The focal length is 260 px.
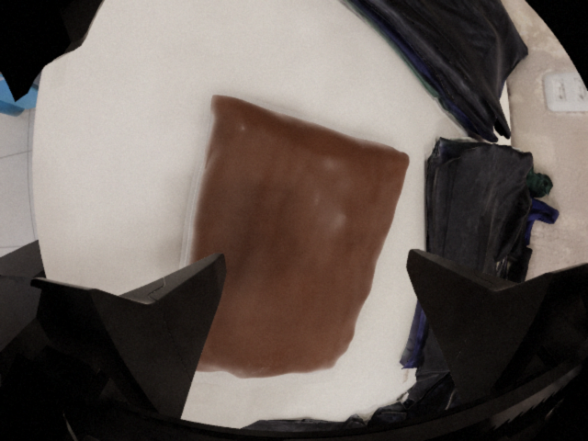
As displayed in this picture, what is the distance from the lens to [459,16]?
225mm

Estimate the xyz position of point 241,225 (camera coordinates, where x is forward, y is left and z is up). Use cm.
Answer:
(18.8, 3.9, -0.4)

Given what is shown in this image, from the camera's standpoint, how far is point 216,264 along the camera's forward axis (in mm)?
99

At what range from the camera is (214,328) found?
0.20 meters

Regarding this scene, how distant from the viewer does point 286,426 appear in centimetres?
29.9

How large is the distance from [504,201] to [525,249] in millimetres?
144

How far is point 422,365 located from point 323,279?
262 millimetres

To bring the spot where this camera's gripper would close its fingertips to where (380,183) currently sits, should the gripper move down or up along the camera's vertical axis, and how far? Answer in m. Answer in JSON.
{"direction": "up", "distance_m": 0.054}

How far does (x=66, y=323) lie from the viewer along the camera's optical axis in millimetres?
41

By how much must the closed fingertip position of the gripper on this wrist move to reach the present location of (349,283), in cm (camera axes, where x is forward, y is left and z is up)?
(12.0, -4.1, -4.0)

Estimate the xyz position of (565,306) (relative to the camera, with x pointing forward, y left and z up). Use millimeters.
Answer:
(35, -68, -22)

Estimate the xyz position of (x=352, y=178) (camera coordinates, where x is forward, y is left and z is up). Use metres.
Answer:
(0.219, -0.051, 0.037)

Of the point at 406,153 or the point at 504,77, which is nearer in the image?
the point at 406,153

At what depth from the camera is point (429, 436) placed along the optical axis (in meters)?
0.02

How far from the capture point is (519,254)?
351 millimetres

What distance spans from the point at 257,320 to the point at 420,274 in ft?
0.49

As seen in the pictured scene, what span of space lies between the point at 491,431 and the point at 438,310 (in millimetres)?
58

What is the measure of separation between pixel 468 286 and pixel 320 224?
14.9cm

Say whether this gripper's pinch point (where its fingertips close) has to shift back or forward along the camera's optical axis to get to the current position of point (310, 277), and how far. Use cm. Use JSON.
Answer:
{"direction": "forward", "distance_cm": 10.0}

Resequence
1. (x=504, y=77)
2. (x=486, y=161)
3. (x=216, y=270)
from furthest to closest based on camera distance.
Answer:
1. (x=504, y=77)
2. (x=486, y=161)
3. (x=216, y=270)

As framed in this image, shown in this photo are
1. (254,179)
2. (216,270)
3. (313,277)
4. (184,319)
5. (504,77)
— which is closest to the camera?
(184,319)

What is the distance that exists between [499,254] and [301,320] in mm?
364

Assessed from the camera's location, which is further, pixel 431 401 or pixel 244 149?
pixel 431 401

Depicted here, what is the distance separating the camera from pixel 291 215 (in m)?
0.20

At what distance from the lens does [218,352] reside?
0.678ft

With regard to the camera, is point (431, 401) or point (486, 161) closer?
point (486, 161)

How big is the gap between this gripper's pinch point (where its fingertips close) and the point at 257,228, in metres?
0.09
